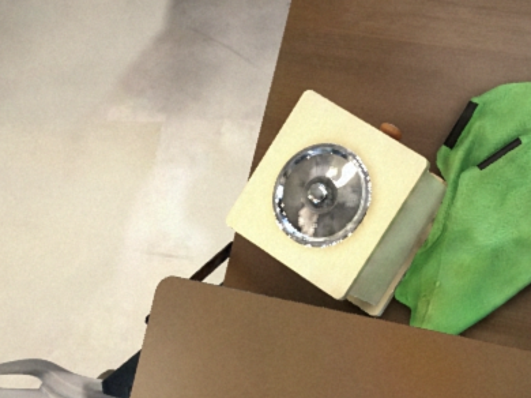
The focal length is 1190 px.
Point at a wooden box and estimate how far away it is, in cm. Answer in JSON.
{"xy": [399, 229], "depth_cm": 112.4}
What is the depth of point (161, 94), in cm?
217.5
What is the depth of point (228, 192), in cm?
209.0
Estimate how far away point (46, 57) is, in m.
2.288
